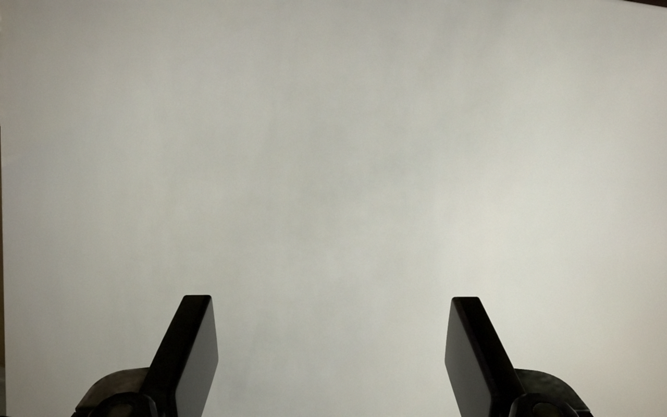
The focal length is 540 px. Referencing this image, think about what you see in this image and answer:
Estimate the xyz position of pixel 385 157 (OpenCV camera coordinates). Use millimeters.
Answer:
(54, -53, 562)

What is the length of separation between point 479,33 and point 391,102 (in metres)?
0.105

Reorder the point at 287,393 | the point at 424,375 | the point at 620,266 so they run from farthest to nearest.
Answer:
the point at 287,393
the point at 424,375
the point at 620,266

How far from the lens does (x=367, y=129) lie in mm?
558

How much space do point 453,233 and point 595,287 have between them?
0.152 meters

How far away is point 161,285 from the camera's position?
675mm

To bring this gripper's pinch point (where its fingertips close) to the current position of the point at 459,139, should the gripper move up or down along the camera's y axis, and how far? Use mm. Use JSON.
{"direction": "up", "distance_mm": 98}

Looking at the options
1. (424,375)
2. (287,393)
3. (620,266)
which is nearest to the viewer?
(620,266)

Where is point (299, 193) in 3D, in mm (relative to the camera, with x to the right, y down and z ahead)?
(-38, -17, 596)

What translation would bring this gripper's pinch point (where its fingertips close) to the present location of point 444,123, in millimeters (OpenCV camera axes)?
(111, -114, 392)

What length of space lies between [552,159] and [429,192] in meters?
0.124

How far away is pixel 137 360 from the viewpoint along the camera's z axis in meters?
0.718

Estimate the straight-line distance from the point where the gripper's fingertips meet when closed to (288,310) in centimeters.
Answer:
50.7

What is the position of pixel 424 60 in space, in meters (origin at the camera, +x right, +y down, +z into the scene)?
(0.090, -0.145, 0.525)

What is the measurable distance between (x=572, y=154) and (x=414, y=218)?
167 millimetres

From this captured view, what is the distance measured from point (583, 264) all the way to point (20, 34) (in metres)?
0.675

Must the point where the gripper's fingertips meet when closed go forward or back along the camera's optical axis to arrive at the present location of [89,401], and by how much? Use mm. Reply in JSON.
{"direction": "back", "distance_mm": 41}

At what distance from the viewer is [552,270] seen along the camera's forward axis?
1.812ft

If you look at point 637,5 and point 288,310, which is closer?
point 637,5

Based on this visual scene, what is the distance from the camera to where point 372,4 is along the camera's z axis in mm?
523

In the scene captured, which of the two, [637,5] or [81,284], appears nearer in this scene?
[637,5]

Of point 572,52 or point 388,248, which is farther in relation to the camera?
point 388,248

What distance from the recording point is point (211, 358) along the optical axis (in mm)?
133

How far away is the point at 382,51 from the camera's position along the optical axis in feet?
1.748

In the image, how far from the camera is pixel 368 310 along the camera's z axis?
2.018 feet

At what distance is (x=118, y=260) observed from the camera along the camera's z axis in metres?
0.680

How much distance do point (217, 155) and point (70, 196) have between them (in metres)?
0.213
